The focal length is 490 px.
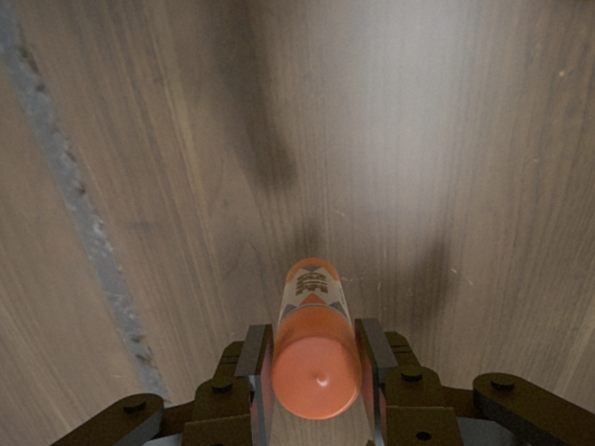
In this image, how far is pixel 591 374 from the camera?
1.365 feet

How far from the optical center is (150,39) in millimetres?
251

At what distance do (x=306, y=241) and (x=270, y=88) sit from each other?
0.109 meters

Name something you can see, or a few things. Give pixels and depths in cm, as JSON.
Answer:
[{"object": "orange cap", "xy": [315, 372], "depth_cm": 14.0}]

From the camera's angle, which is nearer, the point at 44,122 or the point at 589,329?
the point at 44,122

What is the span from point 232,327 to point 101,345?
0.109 meters

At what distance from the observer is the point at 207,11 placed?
0.243 metres

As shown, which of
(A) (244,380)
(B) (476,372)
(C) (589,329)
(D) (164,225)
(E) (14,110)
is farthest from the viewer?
(B) (476,372)

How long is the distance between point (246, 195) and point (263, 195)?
0.010m

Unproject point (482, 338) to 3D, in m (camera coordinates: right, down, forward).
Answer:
(0.146, 0.091, 0.389)

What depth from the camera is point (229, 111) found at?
27.4cm

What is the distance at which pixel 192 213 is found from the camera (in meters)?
0.317

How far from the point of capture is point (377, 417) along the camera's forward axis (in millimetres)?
121

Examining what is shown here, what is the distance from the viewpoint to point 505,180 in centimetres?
30.1

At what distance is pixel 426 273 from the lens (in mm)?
347

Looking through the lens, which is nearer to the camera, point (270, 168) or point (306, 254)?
point (270, 168)

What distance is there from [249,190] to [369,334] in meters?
0.182

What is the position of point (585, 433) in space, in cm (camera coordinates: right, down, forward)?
(5.1, 3.7, 8.7)
